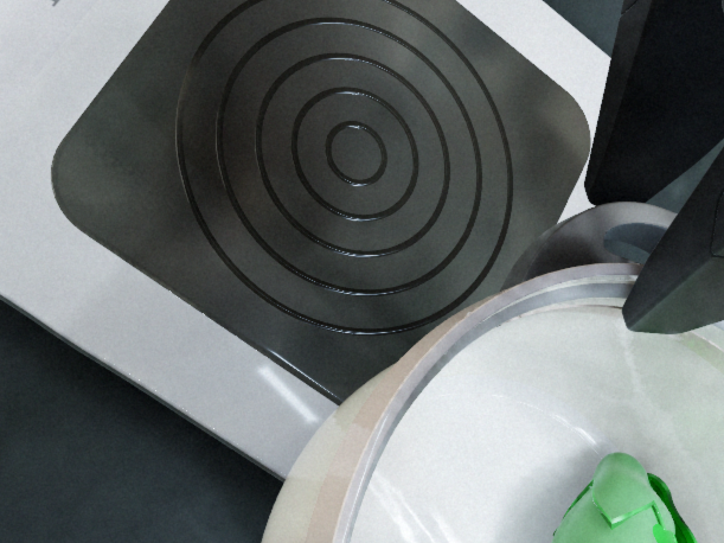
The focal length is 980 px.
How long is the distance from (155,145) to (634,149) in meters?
0.107

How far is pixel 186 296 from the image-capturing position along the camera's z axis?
0.218m

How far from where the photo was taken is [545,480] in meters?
0.211

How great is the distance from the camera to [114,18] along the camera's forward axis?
22.6 cm

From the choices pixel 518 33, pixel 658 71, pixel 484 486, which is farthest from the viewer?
pixel 518 33

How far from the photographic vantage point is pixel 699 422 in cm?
20.2

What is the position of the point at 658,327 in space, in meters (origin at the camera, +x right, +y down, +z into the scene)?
(0.050, 0.009, 0.165)

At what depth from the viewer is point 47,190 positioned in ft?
0.690

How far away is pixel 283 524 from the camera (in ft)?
0.533

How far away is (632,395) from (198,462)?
0.107 meters

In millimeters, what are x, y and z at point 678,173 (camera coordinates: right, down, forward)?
(57, -18, 179)

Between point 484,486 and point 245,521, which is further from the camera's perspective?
point 245,521

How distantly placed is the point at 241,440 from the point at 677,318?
0.327 feet

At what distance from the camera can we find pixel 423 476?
19.9 centimetres

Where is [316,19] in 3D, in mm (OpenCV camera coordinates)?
(-11, -63, 248)

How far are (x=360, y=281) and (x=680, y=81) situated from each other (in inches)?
3.79

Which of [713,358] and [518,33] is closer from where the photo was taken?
[713,358]

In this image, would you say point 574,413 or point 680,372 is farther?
point 574,413

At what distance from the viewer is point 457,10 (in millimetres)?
267

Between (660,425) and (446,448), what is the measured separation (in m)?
0.048

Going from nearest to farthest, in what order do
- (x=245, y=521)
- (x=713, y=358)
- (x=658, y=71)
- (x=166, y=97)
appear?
(x=658, y=71) → (x=713, y=358) → (x=166, y=97) → (x=245, y=521)

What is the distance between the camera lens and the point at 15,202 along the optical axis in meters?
0.207

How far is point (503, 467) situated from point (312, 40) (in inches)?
4.49
